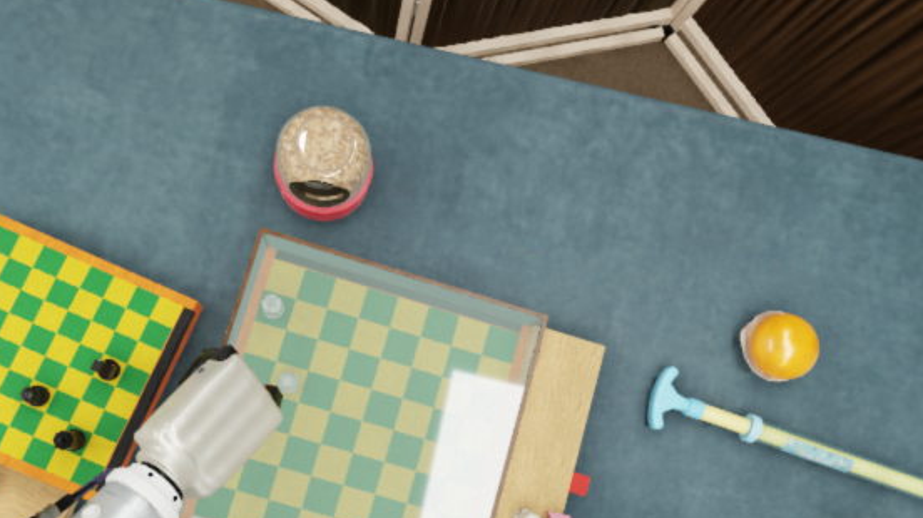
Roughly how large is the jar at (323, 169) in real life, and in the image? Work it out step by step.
Physical size ≈ 12.7 cm
Opposite edges: (323, 105), (323, 220)
Apparent size = 220 − 105 = 115 px
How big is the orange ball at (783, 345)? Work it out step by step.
Physical size ≈ 7.4 cm
Opposite edges: (749, 345), (818, 345)
Apparent size = 818 − 749 = 69 px
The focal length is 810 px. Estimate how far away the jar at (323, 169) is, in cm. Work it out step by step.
Distance from the camera = focal length × physical size ÷ apparent size = 810 × 12.7 ÷ 115 = 89.5 cm
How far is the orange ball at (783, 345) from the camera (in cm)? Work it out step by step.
Distance from the camera = focal length × physical size ÷ apparent size = 810 × 7.4 ÷ 69 = 86.9 cm
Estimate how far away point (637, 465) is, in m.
0.933
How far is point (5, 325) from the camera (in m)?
0.830
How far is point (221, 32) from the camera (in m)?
0.935
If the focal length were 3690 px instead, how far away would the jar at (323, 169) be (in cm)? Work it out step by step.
Distance from the camera = focal length × physical size ÷ apparent size = 3690 × 12.7 ÷ 115 = 407.5 cm
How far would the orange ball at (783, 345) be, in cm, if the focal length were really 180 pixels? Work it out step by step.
Distance from the camera = focal length × physical size ÷ apparent size = 180 × 7.4 ÷ 69 = 19.3 cm
